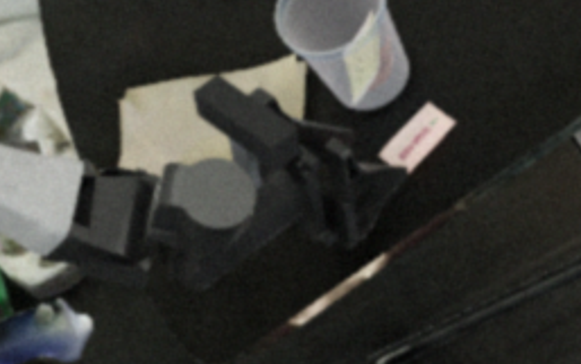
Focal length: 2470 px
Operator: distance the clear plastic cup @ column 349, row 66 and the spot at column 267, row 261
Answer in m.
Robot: 0.17 metres
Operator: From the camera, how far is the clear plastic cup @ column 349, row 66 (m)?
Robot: 1.99 metres
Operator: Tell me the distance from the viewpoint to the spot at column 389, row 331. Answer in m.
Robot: 3.10 metres
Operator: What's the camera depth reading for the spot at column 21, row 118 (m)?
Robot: 3.29 metres
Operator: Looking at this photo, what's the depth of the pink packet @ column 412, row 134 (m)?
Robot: 2.03 metres
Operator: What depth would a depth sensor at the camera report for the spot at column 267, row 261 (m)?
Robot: 2.02 metres
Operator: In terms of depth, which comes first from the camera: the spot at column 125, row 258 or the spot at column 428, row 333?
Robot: The spot at column 125, row 258
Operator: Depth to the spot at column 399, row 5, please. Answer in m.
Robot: 2.10 metres
